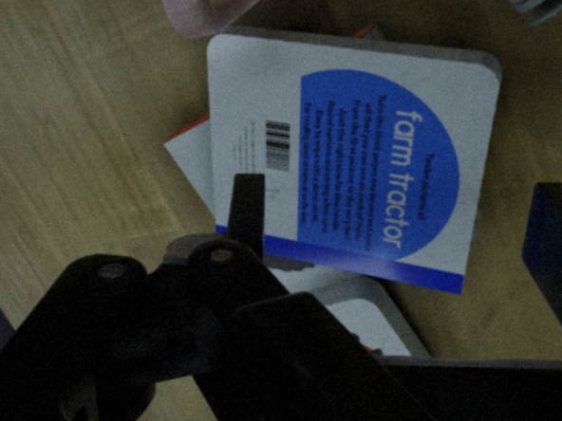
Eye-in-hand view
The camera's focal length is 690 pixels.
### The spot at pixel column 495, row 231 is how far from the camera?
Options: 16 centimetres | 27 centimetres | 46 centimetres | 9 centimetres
27 centimetres

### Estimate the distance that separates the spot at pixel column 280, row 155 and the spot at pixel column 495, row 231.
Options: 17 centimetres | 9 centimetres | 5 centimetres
9 centimetres

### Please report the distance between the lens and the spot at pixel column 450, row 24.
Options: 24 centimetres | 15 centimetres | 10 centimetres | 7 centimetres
24 centimetres

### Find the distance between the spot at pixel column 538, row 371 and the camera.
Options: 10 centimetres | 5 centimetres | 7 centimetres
10 centimetres

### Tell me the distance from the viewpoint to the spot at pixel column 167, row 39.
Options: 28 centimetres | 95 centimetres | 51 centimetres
28 centimetres

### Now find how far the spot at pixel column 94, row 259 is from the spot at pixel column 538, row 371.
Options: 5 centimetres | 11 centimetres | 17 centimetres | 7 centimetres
7 centimetres

